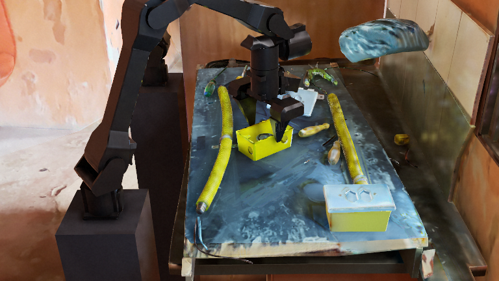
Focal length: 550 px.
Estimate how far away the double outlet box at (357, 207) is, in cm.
90.9
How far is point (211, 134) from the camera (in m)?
1.273
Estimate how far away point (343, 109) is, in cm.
137.2
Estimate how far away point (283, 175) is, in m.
1.114
